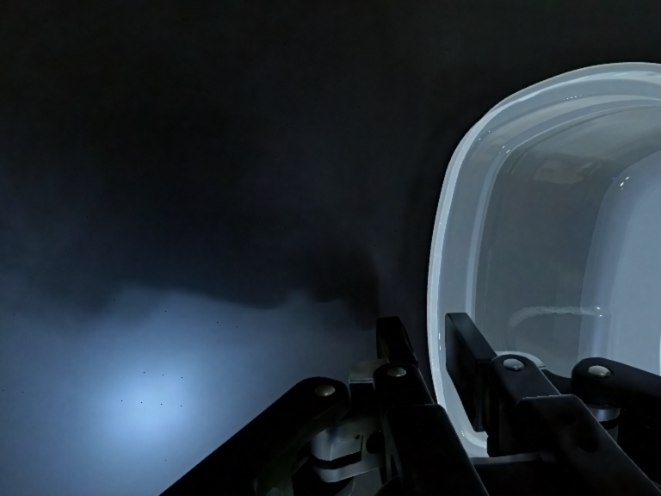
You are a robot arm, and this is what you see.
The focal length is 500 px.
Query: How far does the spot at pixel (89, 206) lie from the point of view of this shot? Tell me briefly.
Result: Maybe 14.5 cm.
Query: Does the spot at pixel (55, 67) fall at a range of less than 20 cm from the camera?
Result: Yes
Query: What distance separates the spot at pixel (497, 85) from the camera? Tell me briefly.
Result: Roughly 18.6 cm from the viewpoint.
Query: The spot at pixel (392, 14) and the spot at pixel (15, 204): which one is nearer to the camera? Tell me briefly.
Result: The spot at pixel (15, 204) is the nearer one.
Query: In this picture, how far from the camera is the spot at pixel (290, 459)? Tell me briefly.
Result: The depth is 10.3 cm.
